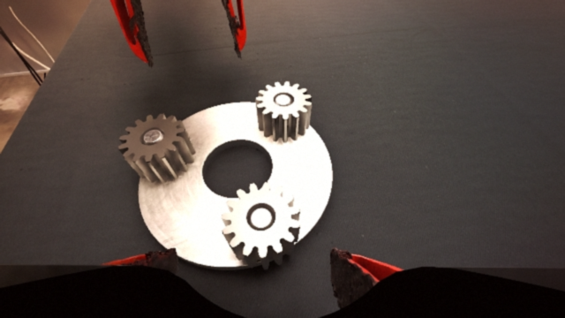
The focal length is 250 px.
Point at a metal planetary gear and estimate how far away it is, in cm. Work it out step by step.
Pixel: (266, 241)
Opposite edges: (259, 190), (263, 268)
Span in pixels = √((263 - 259)² + (268 - 190)²) = 78 px
True span ≈ 4.2 cm
Depth = focal length × true span / span in pixels = 250 × 4.2 / 78 = 13.5 cm
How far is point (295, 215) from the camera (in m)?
0.133
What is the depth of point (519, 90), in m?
0.242
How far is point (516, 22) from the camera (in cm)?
32.0
